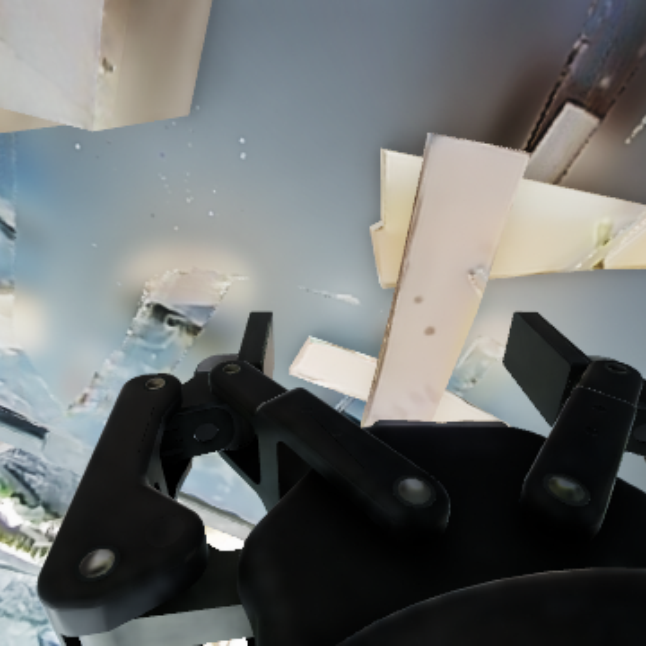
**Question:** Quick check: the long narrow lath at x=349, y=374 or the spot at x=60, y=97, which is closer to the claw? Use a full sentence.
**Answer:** Of the two candidates, the long narrow lath at x=349, y=374 and the spot at x=60, y=97, the one nearest the TCP is the spot at x=60, y=97.

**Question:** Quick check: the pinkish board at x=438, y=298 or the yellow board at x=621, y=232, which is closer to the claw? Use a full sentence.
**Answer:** Of the two candidates, the pinkish board at x=438, y=298 and the yellow board at x=621, y=232, the one nearest the TCP is the pinkish board.

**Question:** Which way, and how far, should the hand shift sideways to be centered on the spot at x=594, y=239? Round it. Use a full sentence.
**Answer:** Lining my fingers up with the spot at x=594, y=239 takes a sideways move of 7 inches to the right.

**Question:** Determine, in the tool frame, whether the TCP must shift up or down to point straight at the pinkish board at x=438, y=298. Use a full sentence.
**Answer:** In the gripper's own frame, pointing straight at the pinkish board at x=438, y=298 requires the gripper to move down.

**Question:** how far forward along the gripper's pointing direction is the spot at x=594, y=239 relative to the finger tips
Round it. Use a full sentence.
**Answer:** Projected onto the approach axis, the distance from the fingertips to the spot at x=594, y=239 comes to 7 inches.

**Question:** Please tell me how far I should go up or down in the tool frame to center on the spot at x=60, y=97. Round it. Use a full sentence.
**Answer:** For the arm to point straight at the spot at x=60, y=97, its up/down shift in the tool frame is 3 inches up.

